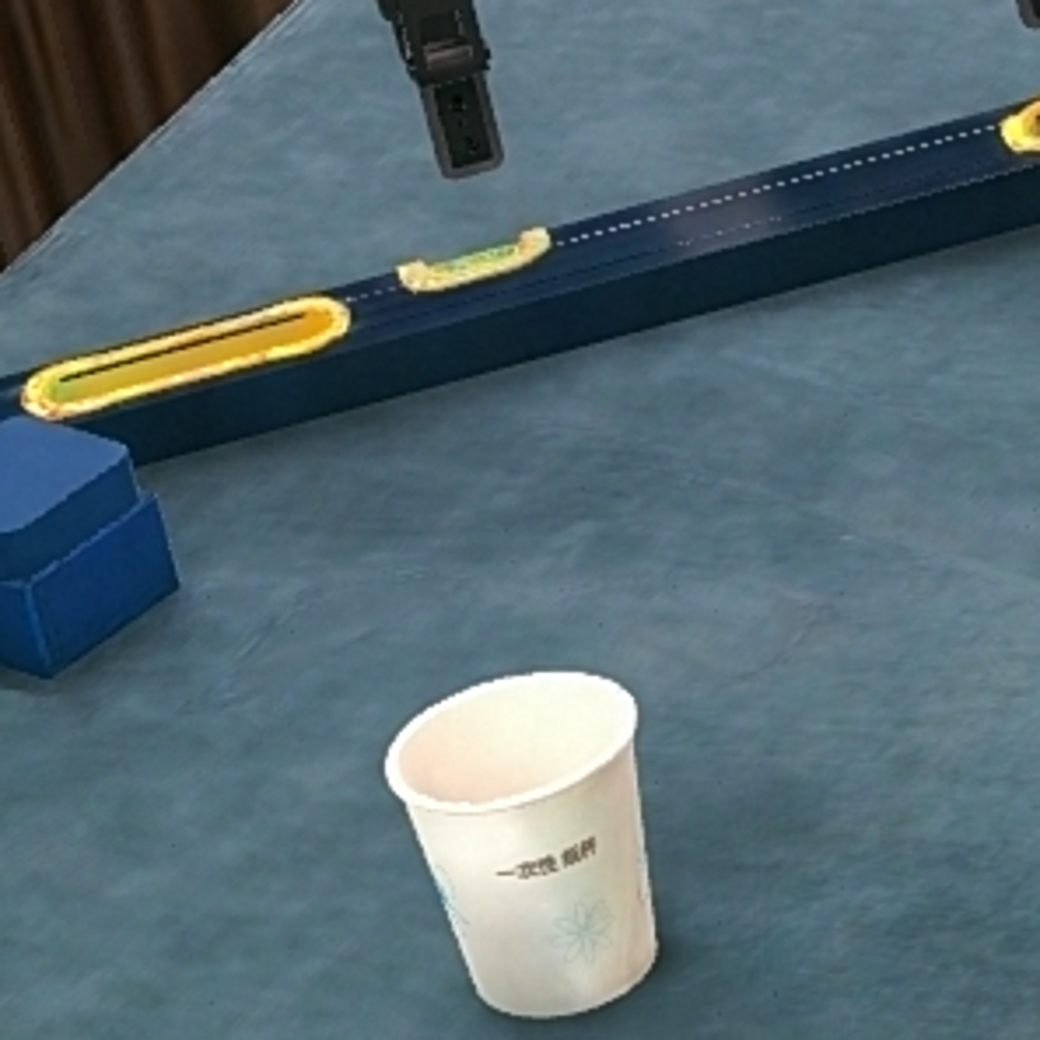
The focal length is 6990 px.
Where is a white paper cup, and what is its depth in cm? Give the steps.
Position in the image: (544, 842)
Endpoints: (506, 679), (534, 1014)
Apparent size = √((534 - 506)² + (1014 - 679)²) = 336 px
Physical size ≈ 9.8 cm
Distance from the camera = focal length · physical size / apparent size = 6990 · 9.8 / 336 = 203.9 cm
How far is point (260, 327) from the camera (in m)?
2.40
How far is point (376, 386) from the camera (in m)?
2.38
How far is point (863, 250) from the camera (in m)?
2.39
